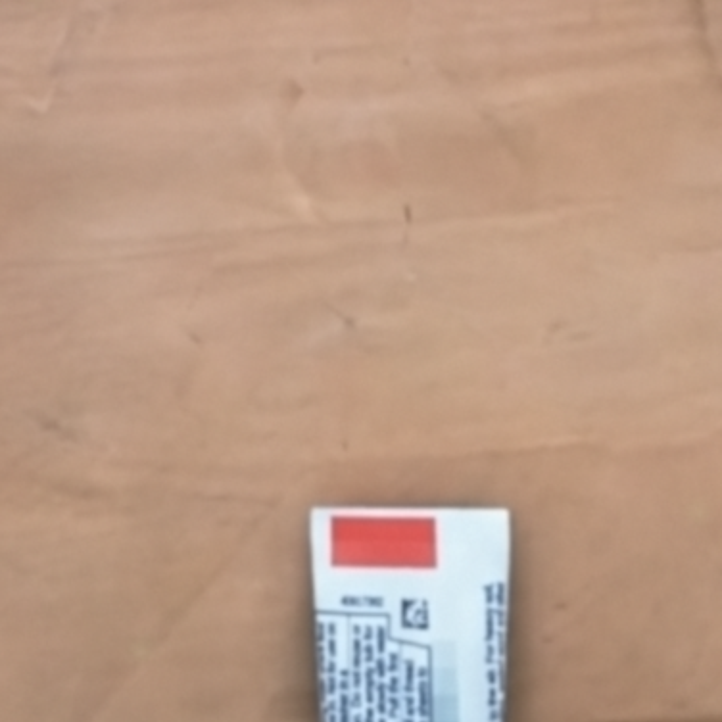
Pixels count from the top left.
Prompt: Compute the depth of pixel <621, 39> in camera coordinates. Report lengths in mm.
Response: About 130 mm from the camera.

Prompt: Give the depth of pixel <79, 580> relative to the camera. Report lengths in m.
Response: Depth: 0.118 m.

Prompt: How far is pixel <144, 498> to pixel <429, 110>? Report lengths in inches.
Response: Somewhere around 3.6 in.

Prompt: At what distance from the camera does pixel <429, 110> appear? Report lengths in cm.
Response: Its depth is about 12.9 cm.

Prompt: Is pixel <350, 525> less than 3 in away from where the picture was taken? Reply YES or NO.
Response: NO

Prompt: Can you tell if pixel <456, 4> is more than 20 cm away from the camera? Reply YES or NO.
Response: NO

